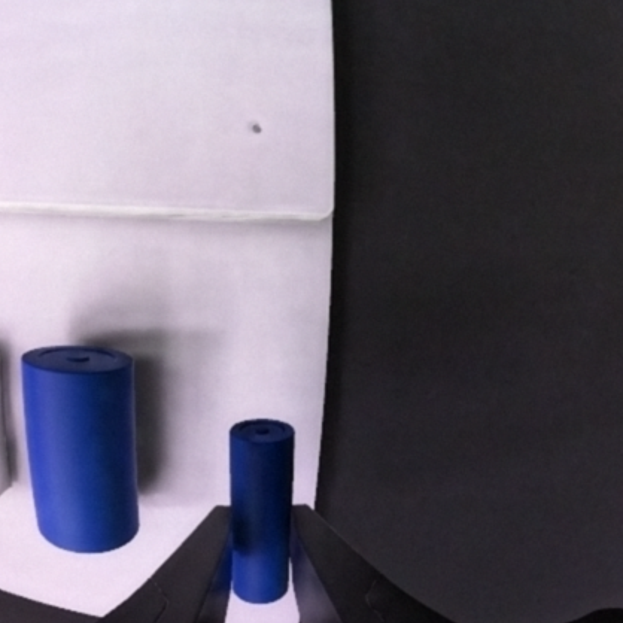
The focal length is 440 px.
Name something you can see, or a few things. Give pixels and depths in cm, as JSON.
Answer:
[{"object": "thin blue rod", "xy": [254, 528], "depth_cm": 9.4}, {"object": "thick blue cylinder", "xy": [79, 395], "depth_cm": 9.8}]

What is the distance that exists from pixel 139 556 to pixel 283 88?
168 mm

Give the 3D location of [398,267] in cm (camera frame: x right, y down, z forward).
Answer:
(2.9, -1.4, 14.5)

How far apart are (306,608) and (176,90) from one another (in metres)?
0.135

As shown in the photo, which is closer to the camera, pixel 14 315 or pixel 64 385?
pixel 64 385

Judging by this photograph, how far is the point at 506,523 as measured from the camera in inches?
6.54

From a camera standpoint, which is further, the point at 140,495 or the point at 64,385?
the point at 140,495

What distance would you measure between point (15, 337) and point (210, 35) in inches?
4.63

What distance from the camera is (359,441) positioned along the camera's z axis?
15.0 centimetres

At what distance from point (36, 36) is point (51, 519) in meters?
0.149

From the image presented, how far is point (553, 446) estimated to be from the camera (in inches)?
6.48

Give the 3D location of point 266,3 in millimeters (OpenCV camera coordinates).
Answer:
(-12, -92, 109)

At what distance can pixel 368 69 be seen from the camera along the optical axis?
135mm

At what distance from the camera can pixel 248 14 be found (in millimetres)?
108

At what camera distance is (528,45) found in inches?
5.62

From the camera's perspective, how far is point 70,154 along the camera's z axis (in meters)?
0.106

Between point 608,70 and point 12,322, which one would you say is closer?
point 12,322

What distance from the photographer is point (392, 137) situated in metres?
0.139
